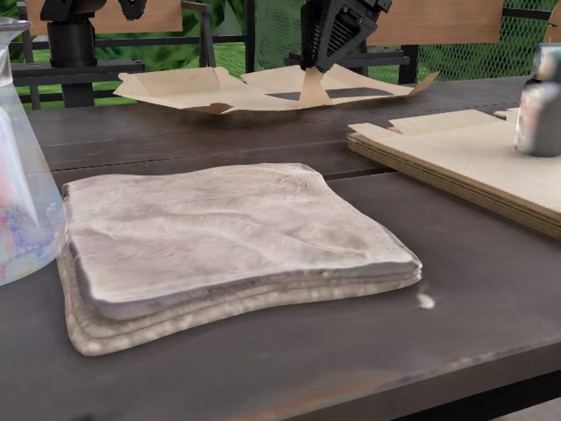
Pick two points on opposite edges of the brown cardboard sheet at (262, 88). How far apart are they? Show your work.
True size ≈ 41.0 cm
Opposite edges: (113, 93), (429, 84)
Size in pixels = sqrt((429 - 113)^2 + (93 - 84)^2) = 316 px
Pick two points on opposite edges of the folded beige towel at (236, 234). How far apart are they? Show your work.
True size ≈ 17.4 cm
Opposite edges: (59, 274), (354, 208)
Size in pixels = sqrt((354 - 59)^2 + (274 - 208)^2) = 302 px
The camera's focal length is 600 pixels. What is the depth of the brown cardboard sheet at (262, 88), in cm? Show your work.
Depth = focal length * true size / size in pixels = 600 * 41.0 / 316 = 77.8 cm
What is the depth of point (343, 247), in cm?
31.9
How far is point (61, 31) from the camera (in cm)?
84.1
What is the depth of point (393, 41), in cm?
148.8
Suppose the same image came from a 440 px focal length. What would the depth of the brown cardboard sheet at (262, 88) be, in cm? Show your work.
Depth = focal length * true size / size in pixels = 440 * 41.0 / 316 = 57.1 cm
